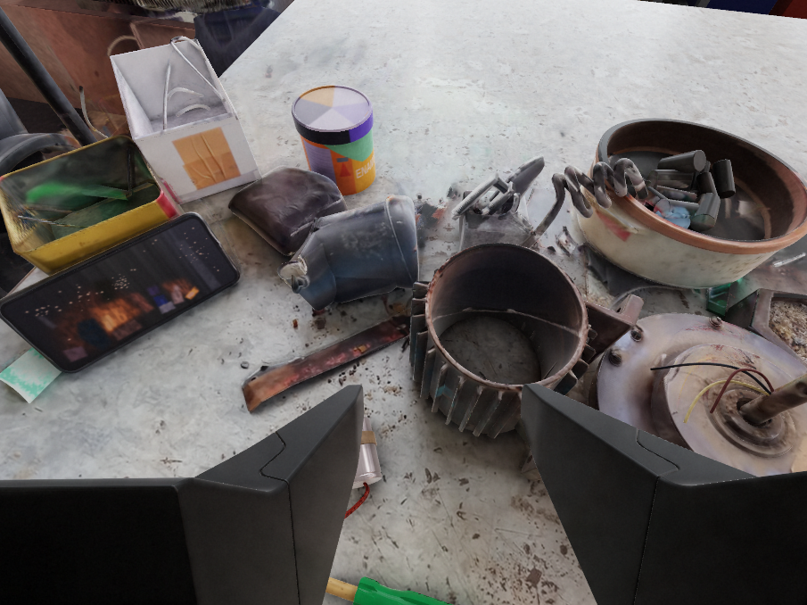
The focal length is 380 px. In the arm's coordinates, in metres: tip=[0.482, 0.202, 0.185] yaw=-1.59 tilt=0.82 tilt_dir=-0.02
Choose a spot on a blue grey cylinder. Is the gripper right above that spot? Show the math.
Blue grey cylinder: pixel (364, 252)
Spot straight below the gripper: (420, 494)
Offset right in the picture ≈ -0.052 m
Offset up in the picture ≈ 0.201 m
Picture right, in the arm's axes = (cos(yaw), sin(yaw)) = (cos(-1.59), sin(-1.59)) = (-0.019, -1.000)
Picture up, in the arm's axes = (-sin(yaw), cos(yaw)) = (1.000, -0.019)
Move = offset right × picture right + offset up × picture up = -0.052 × (-0.019, -1.000) + 0.201 × (1.000, -0.019) = (0.202, 0.048) m
Target = tip + move = (0.482, 0.202) + (0.202, 0.048) = (0.684, 0.250) m
Length of the move = √(0.202² + 0.048²) = 0.208 m
Lined up (within 0.02 m)? 0.208 ≥ 0.02, so no
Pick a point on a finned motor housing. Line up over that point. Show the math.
Finned motor housing: pixel (561, 328)
Spot straight below the gripper: (420, 494)
Offset right in the picture ≈ 0.117 m
Offset up in the picture ≈ 0.114 m
Picture right, in the arm's axes = (cos(yaw), sin(yaw)) = (cos(-1.59), sin(-1.59)) = (-0.019, -1.000)
Picture up, in the arm's axes = (-sin(yaw), cos(yaw)) = (1.000, -0.019)
Move = offset right × picture right + offset up × picture up = 0.117 × (-0.019, -1.000) + 0.114 × (1.000, -0.019) = (0.112, -0.119) m
Target = tip + move = (0.482, 0.202) + (0.112, -0.119) = (0.594, 0.083) m
Length of the move = √(0.112² + (-0.119)²) = 0.163 m
Lined up already (within 0.02 m)? 0.163 ≥ 0.02, so no
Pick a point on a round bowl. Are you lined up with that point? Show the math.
Round bowl: pixel (705, 224)
Spot straight below the gripper: (420, 494)
Offset right in the picture ≈ 0.296 m
Offset up in the picture ≈ 0.237 m
Picture right, in the arm's axes = (cos(yaw), sin(yaw)) = (cos(-1.59), sin(-1.59)) = (-0.019, -1.000)
Picture up, in the arm's axes = (-sin(yaw), cos(yaw)) = (1.000, -0.019)
Move = offset right × picture right + offset up × picture up = 0.296 × (-0.019, -1.000) + 0.237 × (1.000, -0.019) = (0.231, -0.301) m
Target = tip + move = (0.482, 0.202) + (0.231, -0.301) = (0.713, -0.099) m
Length of the move = √(0.231² + (-0.301)²) = 0.379 m
Lined up (within 0.02 m)? 0.379 ≥ 0.02, so no
